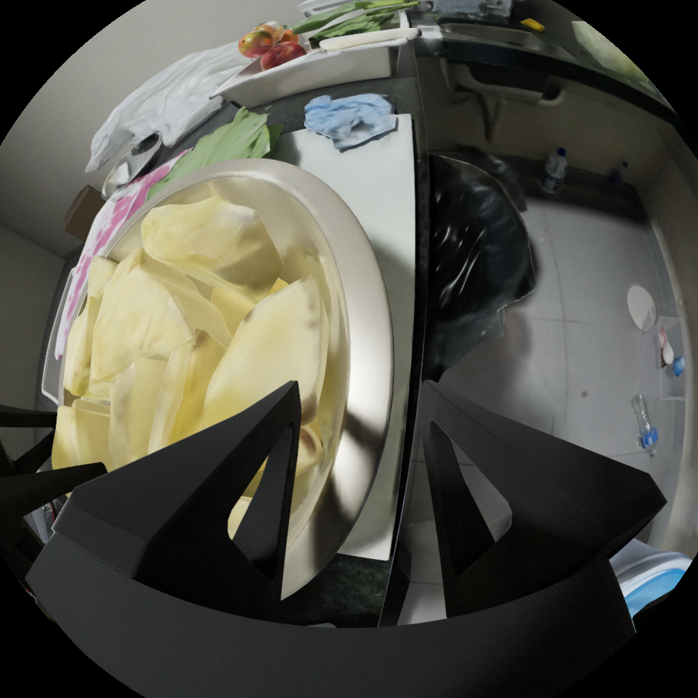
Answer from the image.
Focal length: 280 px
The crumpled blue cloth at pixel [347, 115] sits 27cm from the camera.
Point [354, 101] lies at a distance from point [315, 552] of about 47cm.
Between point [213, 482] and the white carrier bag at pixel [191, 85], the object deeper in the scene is the white carrier bag at pixel [191, 85].
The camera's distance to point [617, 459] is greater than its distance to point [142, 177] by 41cm.
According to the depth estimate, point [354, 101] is 28cm from the camera.
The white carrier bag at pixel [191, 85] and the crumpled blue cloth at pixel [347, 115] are 43cm apart.
